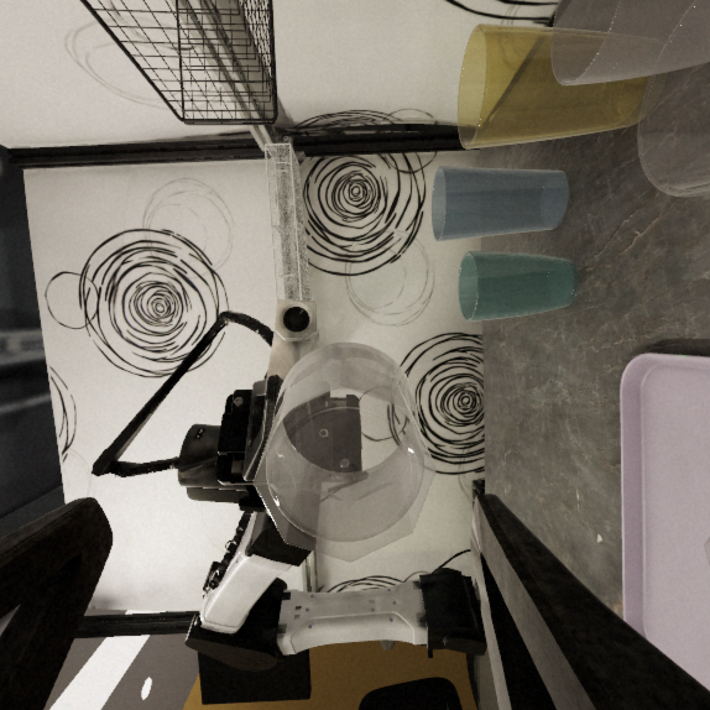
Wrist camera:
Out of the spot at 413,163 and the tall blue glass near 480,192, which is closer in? the tall blue glass near 480,192
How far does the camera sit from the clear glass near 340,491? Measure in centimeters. ~13.8 centimeters
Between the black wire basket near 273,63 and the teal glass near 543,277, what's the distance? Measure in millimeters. ~334 millimeters
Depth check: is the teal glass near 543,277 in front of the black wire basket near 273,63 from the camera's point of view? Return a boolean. false
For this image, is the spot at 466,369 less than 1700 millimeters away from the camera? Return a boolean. true
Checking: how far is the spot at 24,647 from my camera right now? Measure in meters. ~0.077 meters
